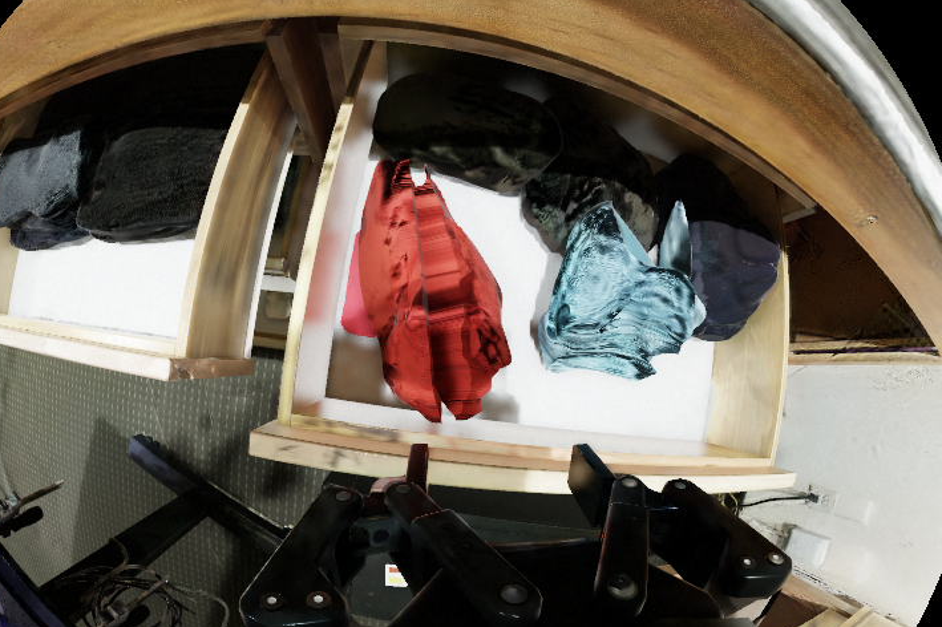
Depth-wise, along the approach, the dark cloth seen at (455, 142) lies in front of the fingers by 263 millimeters.
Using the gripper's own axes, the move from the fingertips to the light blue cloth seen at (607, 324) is 157 millimeters right, 35 millimeters up and 232 millimeters forward.
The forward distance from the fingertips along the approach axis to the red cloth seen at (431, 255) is 241 millimeters.
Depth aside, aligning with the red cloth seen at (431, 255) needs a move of 36 millimeters left and 102 millimeters up.
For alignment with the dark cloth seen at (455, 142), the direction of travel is left.
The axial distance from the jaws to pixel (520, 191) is 352 millimeters.
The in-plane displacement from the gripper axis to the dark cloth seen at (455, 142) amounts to 10 millimeters left and 235 millimeters up.
